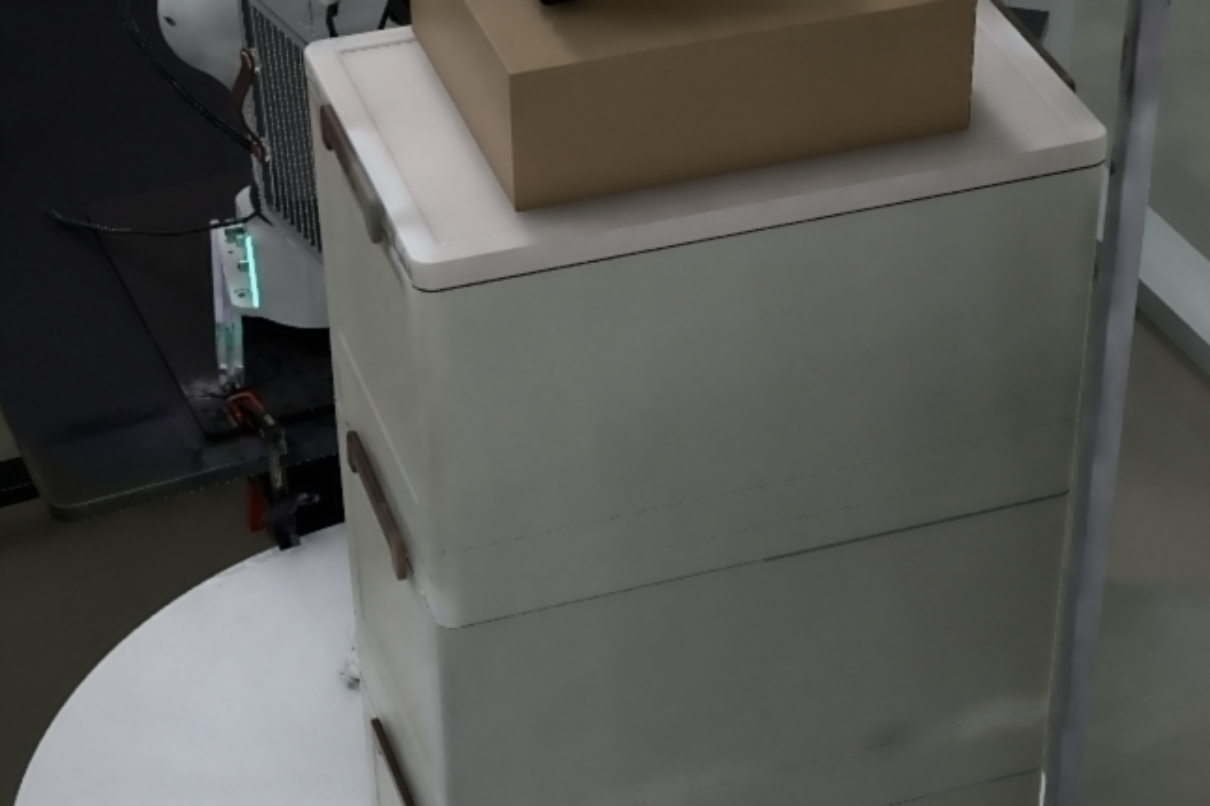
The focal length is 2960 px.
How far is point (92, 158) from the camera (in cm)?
328.9
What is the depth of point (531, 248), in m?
1.82
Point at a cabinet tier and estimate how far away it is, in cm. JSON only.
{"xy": [495, 776], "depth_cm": 206.6}
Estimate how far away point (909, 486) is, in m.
2.04
